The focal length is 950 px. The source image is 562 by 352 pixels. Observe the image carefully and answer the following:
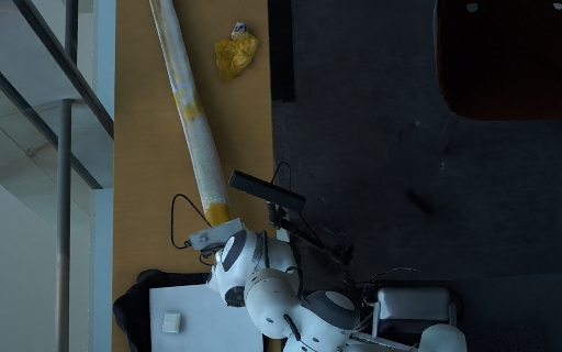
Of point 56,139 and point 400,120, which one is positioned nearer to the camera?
point 56,139

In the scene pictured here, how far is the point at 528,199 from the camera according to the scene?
3379 mm

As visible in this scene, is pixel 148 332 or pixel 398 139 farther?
pixel 398 139

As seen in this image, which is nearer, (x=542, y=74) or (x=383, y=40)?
(x=542, y=74)

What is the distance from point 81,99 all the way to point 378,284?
0.949 m

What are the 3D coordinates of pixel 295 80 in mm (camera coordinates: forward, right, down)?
(3565, 55, -355)

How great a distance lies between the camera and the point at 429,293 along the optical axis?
2464mm

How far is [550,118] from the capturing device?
3003 mm

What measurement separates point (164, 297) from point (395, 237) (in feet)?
3.507

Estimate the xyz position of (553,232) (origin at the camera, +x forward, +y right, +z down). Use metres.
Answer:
(3.340, 0.955, 0.198)

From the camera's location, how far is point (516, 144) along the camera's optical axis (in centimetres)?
344.0

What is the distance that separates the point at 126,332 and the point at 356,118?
134.3 centimetres

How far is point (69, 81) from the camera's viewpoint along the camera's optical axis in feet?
8.199

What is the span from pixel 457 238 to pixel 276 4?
1121 millimetres

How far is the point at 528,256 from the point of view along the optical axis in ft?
10.896

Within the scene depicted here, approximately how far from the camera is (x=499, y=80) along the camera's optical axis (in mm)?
3056

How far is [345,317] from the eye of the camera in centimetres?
191.9
